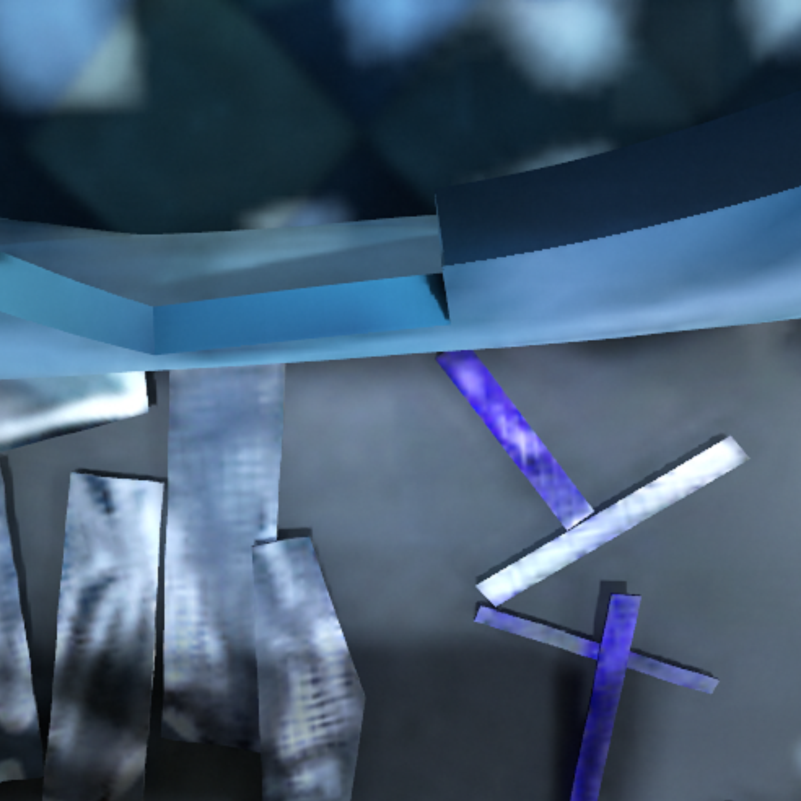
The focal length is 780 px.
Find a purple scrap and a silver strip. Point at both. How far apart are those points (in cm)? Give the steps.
Purple scrap: pixel (512, 427), depth ≈ 10.7 cm
Silver strip: pixel (318, 744), depth ≈ 12.2 cm
Difference across the image ≈ 5.5 cm
Depth difference = 12.2 - 10.7 = 1.5 cm
Distance = √(difference across the image² + depth difference²) = √(5.5² + 1.5²) = 5.7 cm
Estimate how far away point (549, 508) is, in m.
0.113
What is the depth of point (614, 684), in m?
0.117
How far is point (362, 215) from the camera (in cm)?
10.0
